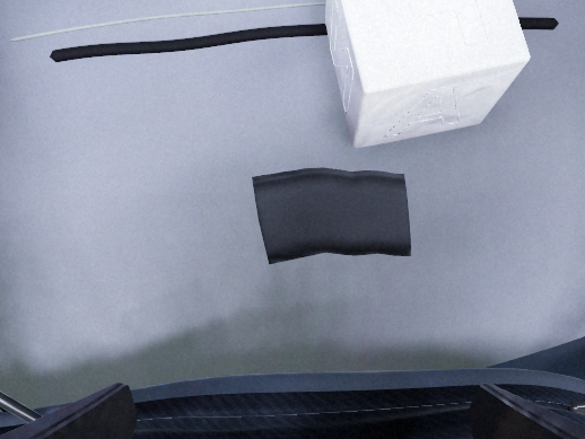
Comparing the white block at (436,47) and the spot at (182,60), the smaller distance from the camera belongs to the white block at (436,47).
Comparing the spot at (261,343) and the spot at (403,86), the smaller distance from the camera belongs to the spot at (403,86).
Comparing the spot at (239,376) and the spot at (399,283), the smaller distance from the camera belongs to the spot at (239,376).
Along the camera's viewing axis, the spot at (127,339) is 19 centimeters out.
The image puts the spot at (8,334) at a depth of 18 centimeters.
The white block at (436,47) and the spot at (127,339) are 14 centimeters apart.
